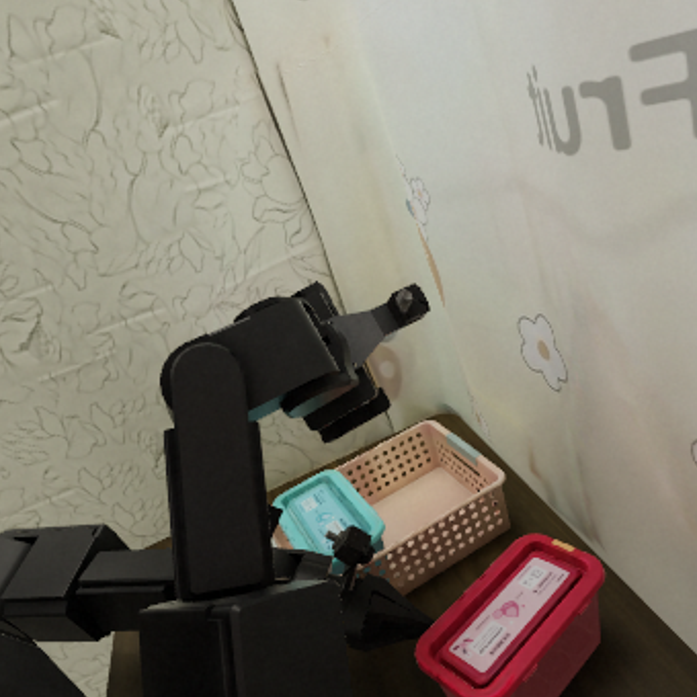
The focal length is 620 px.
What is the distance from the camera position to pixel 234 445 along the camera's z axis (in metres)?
0.381

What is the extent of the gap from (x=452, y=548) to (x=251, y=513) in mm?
435

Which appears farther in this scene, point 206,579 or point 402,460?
point 402,460

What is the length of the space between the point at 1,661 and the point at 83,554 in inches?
16.84

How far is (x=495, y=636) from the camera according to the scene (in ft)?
1.708

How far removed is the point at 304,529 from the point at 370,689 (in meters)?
0.205

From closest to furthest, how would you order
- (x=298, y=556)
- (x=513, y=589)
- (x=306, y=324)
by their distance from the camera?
1. (x=306, y=324)
2. (x=513, y=589)
3. (x=298, y=556)

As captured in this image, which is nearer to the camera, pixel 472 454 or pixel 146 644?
pixel 146 644

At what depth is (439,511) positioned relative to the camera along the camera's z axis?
2.770 feet

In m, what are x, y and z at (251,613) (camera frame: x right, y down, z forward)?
(-0.052, 0.143, 0.328)

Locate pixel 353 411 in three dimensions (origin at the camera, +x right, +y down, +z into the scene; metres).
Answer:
(0.005, 0.056, 0.538)

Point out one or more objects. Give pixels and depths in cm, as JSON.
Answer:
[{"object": "red plastic lidded box", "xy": [488, 630], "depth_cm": 52.9}, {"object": "pink basket", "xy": [431, 495], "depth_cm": 88.4}]

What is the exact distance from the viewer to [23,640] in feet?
0.956

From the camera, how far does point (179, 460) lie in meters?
0.373

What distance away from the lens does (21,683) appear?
26.9 cm

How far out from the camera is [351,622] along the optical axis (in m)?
0.556

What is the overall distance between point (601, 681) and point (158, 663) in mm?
416

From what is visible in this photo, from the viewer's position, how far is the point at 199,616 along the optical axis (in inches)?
13.23
